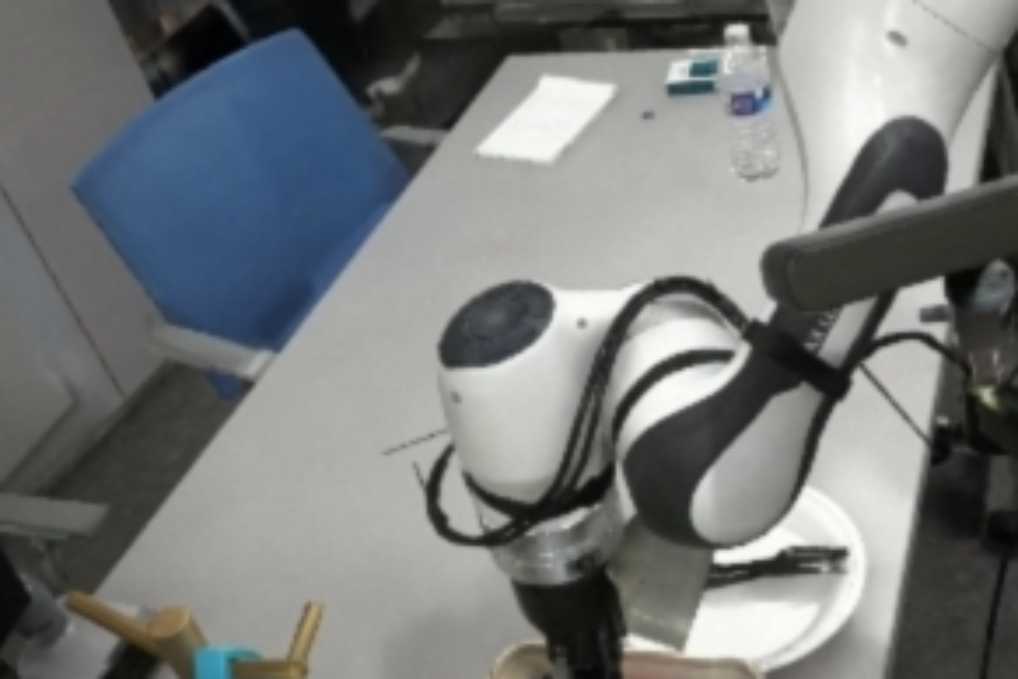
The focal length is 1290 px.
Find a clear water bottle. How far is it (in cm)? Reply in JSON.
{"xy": [757, 103], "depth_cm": 155.4}
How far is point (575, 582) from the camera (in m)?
0.803
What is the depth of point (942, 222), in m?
0.552
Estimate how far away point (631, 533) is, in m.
0.815
